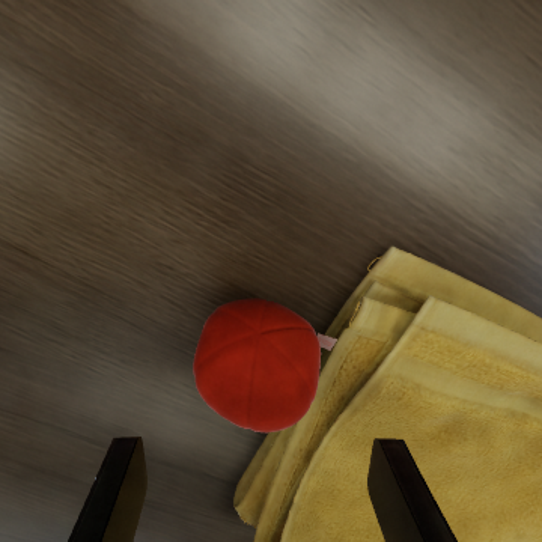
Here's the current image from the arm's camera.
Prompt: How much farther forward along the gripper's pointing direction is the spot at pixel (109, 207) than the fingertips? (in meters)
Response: It's 0.065 m.

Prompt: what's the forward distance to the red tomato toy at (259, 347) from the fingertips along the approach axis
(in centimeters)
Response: About 2.2 cm.

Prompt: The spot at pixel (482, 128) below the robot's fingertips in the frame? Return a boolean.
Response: False.

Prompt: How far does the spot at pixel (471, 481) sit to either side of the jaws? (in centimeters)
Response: Looks like 11.7 cm right.

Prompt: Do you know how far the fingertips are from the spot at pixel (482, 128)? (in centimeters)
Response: About 14.8 cm straight-line.

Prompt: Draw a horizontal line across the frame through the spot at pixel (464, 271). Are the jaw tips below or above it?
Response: In the frame, the jaw tips are below the spot at pixel (464, 271).

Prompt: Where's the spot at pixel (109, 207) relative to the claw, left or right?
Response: Left, I think.

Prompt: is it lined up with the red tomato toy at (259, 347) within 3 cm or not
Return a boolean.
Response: true

